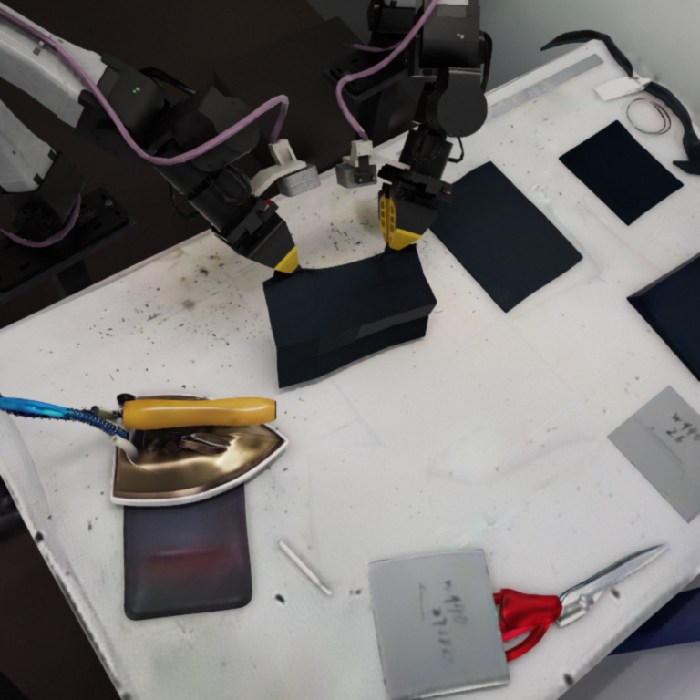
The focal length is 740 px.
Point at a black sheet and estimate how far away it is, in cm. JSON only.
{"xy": [307, 324], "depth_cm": 89.8}
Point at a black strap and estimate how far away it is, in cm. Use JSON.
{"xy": [615, 88], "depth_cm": 128.0}
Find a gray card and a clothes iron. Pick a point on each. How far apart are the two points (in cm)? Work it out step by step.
Gray card: at (429, 637), depth: about 84.9 cm
Clothes iron: at (149, 469), depth: about 85.7 cm
Offset across the image: about 37.3 cm
Depth offset = 85.7 - 84.9 = 0.8 cm
Straight-line distance = sqrt(offset across the image^2 + depth offset^2) = sqrt(37.3^2 + 0.8^2) = 37.3 cm
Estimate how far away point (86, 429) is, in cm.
91.8
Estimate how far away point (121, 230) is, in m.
1.050
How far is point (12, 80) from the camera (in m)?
0.725
